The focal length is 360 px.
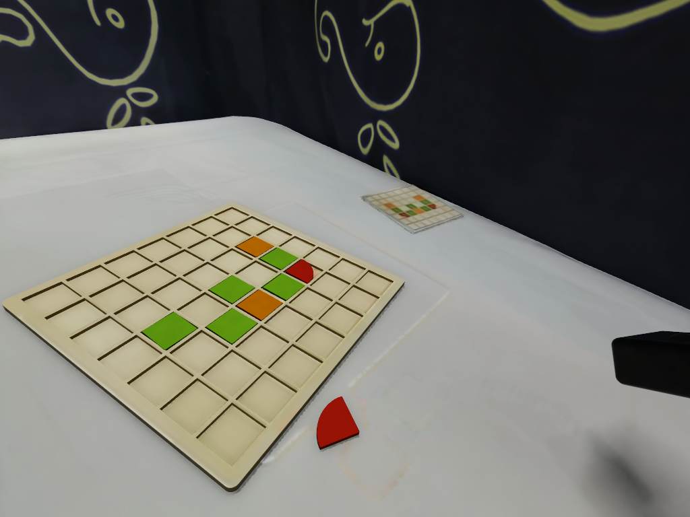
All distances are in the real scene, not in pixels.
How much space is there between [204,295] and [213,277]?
0.02 m

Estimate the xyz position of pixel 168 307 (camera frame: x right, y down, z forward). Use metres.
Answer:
(-0.133, 0.037, 0.267)

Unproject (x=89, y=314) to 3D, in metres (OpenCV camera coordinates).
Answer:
(-0.182, 0.040, 0.254)

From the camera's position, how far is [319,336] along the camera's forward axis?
10.58 inches

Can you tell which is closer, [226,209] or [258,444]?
[258,444]

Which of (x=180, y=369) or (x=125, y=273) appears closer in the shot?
(x=180, y=369)

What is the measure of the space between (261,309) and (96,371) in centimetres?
11.0

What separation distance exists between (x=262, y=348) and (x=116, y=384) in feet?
0.29

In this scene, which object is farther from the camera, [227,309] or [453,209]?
[453,209]

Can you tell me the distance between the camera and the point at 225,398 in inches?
8.49

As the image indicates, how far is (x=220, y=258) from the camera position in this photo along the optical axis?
12.93 inches

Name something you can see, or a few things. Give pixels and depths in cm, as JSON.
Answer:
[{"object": "pattern card", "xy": [412, 199], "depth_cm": 50.2}, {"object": "wooden grid board", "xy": [133, 284], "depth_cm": 28.2}]

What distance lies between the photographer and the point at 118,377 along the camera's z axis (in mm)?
216

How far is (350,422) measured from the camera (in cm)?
21.6

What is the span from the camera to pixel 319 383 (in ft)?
0.76

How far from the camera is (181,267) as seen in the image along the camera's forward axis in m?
0.31

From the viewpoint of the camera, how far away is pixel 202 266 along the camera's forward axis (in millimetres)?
315

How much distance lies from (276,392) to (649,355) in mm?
197
